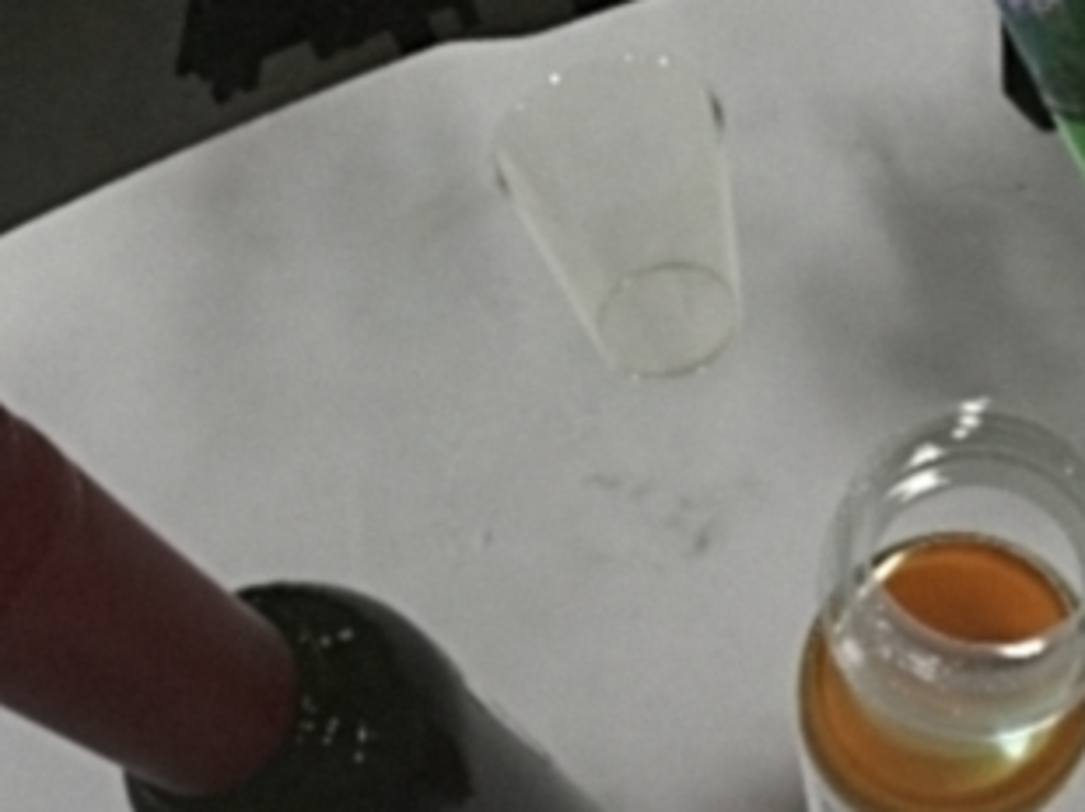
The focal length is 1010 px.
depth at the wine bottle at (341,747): 0.14 m
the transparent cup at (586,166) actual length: 0.11 m
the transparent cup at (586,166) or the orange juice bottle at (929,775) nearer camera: The orange juice bottle
